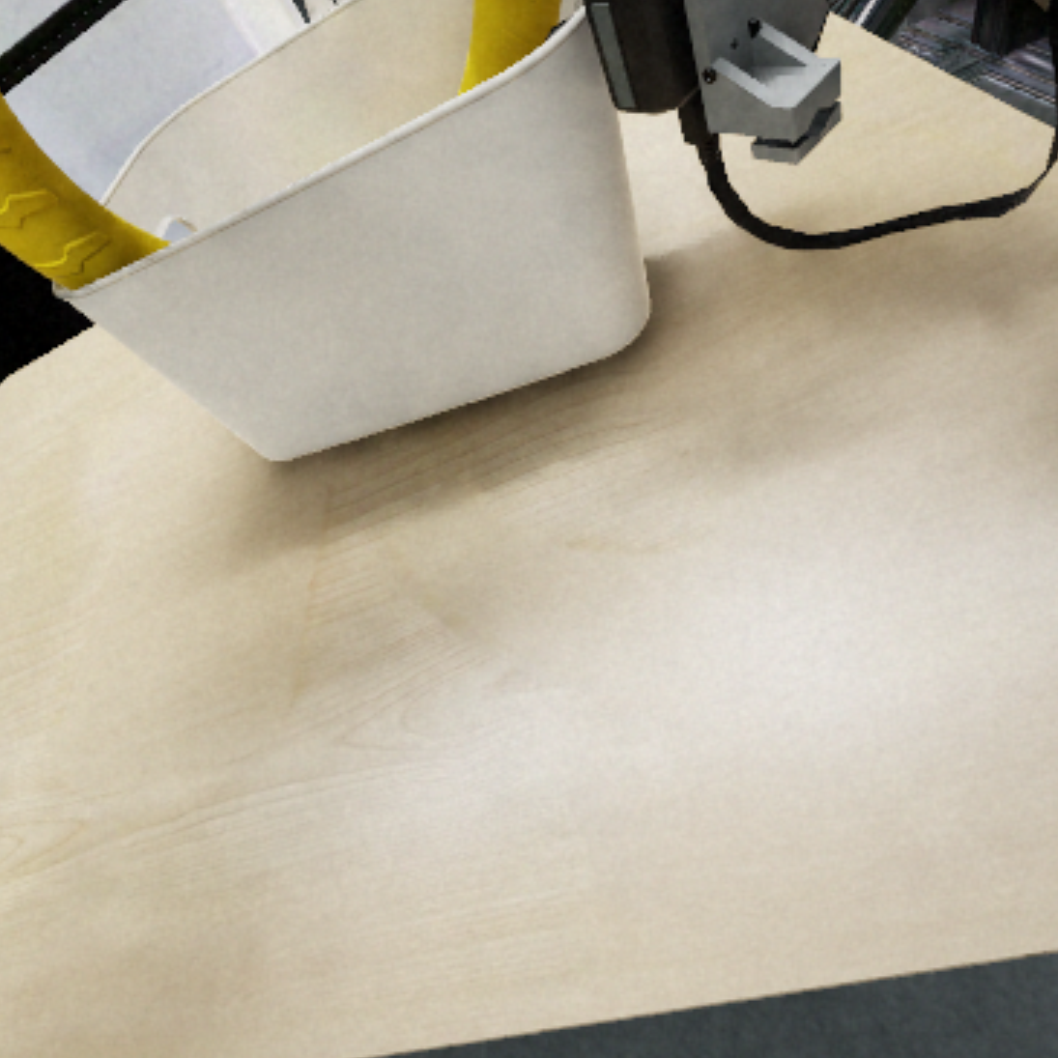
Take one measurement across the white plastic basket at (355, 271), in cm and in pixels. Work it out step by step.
Real size ≈ 23.0 cm
Opposite edges: (294, 31), (422, 416)
Size in pixels = sqrt((422 - 294)^2 + (416 - 31)^2) = 406 px
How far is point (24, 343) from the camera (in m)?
1.61
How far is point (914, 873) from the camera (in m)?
0.16
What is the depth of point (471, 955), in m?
0.20
